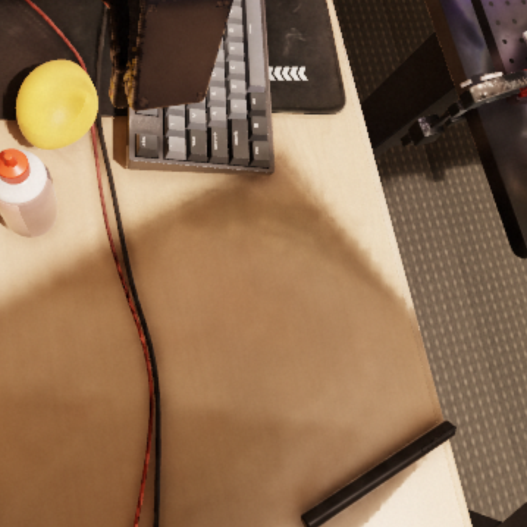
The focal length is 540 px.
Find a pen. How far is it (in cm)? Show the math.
Location: (432, 442)
Endpoints: (304, 525), (453, 425)
Size in pixels = sqrt((453 - 304)**2 + (525 - 425)**2) = 179 px
Actual size ~ 15.7 cm
Depth = focal length * actual size / size in pixels = 540 * 15.7 / 179 = 47.4 cm
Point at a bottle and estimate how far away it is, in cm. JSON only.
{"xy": [28, 215], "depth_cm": 37.1}
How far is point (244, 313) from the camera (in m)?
0.47
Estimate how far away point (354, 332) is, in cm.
49.3
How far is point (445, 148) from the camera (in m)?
1.52
